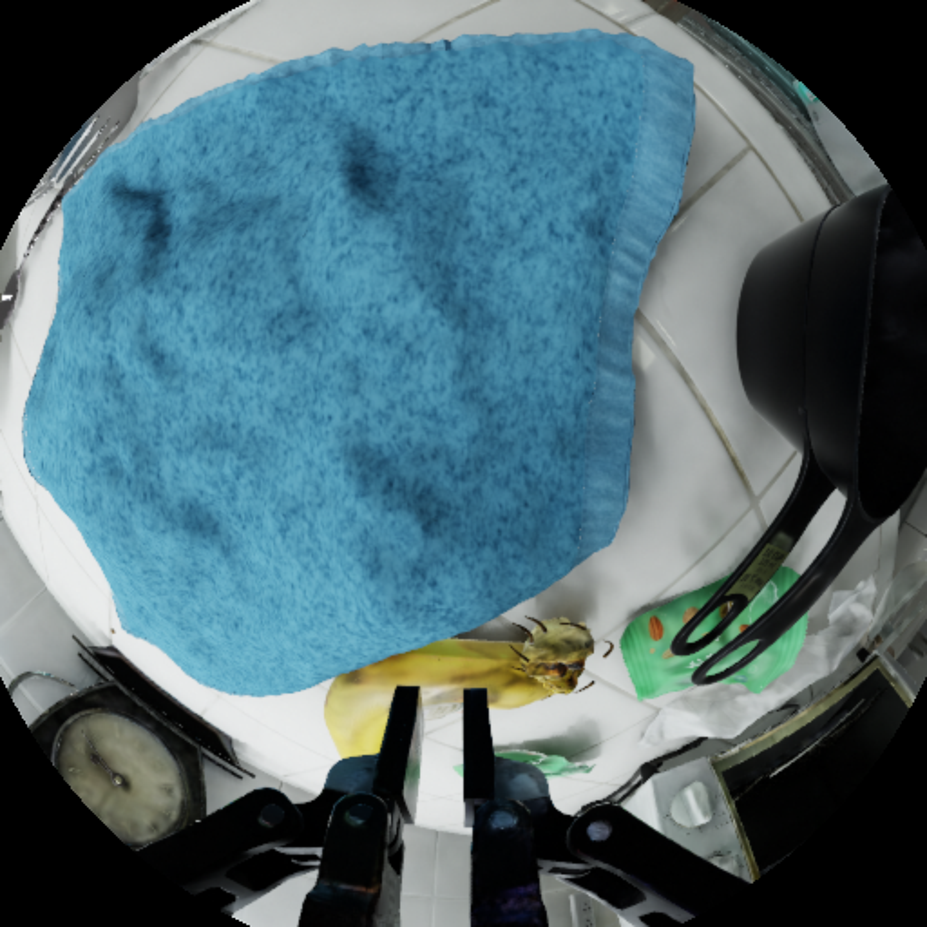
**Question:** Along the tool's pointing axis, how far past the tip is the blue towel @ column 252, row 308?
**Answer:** Roughly 1.4 cm.

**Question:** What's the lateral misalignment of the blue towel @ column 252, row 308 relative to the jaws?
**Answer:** Left by 5.4 cm.

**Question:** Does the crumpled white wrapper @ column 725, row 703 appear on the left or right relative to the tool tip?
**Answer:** Right.

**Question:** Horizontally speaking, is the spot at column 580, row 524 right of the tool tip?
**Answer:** Yes.

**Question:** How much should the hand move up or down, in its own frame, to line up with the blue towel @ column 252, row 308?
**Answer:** Up by 11.7 cm.

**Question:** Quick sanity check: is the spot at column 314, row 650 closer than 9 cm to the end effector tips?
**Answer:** Yes.

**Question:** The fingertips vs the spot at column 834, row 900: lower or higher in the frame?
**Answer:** Higher.

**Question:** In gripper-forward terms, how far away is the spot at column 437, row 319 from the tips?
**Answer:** Roughly 1.7 cm.

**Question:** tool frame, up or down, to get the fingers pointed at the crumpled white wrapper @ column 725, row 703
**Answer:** Down.

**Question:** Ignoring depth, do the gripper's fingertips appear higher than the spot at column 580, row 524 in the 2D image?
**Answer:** No.

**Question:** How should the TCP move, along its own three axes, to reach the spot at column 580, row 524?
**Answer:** Right by 3.9 cm, then up by 5.4 cm, then forward by 1.7 cm.

